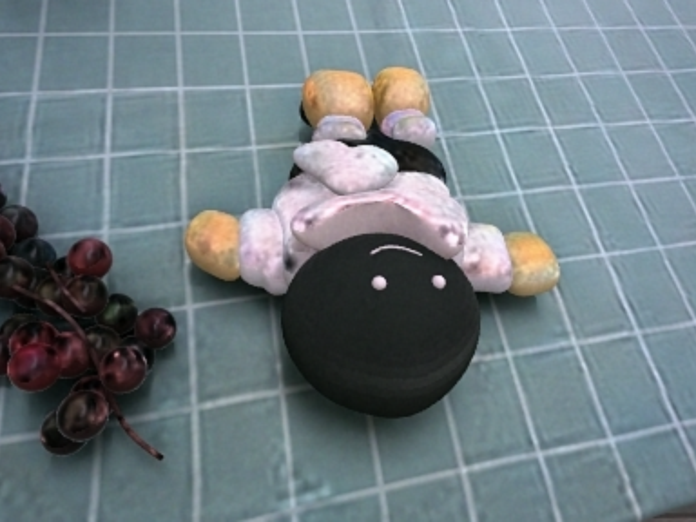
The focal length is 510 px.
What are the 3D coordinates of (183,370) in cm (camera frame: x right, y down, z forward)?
(-7.4, 5.0, 24.2)

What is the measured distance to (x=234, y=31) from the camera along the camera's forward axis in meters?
0.343

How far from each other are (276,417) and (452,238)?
0.370ft

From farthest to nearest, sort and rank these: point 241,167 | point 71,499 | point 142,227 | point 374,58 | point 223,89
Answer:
point 374,58, point 223,89, point 241,167, point 142,227, point 71,499

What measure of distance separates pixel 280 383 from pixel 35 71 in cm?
23.3

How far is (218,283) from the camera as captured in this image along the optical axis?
0.263 m

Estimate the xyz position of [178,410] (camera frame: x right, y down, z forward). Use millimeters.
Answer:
(-74, 66, 234)

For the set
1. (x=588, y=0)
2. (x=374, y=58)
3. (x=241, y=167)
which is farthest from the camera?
(x=588, y=0)

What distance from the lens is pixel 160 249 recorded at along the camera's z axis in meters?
0.268

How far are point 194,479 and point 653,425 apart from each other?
21.9 cm

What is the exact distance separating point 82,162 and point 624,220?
1.026 ft

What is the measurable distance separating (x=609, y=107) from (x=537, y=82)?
54 millimetres

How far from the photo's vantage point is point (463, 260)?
0.797 ft

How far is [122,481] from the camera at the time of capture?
0.220m

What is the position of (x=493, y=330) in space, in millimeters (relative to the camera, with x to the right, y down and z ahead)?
(77, 36, 263)

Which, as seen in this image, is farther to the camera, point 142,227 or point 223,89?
point 223,89

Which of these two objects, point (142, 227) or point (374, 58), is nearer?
point (142, 227)

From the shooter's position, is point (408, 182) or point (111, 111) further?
point (111, 111)

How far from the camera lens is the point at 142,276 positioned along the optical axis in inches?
10.28

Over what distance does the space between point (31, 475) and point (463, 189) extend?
0.249 metres

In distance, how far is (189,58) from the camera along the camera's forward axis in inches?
12.93

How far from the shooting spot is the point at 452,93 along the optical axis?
337 mm

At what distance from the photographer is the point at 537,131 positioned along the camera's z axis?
0.329 metres
